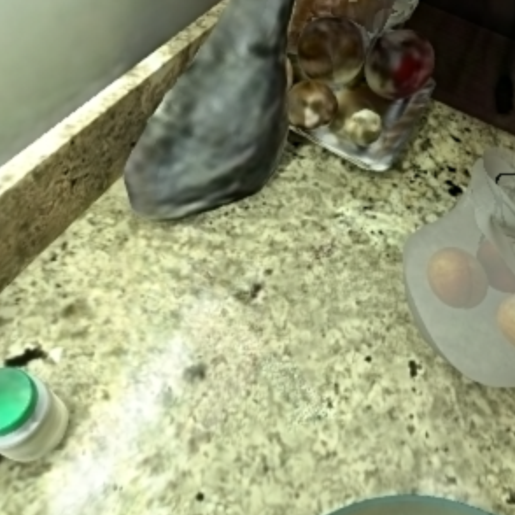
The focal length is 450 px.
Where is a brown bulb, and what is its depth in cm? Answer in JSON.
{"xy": [303, 100], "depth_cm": 57.0}
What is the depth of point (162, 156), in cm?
43.6
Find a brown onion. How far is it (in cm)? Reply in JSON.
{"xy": [328, 58], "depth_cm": 61.7}
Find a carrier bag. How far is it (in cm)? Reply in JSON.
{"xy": [468, 314], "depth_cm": 44.0}
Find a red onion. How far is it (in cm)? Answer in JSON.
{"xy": [393, 56], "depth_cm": 62.3}
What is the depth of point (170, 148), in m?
0.44
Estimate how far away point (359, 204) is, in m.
0.56
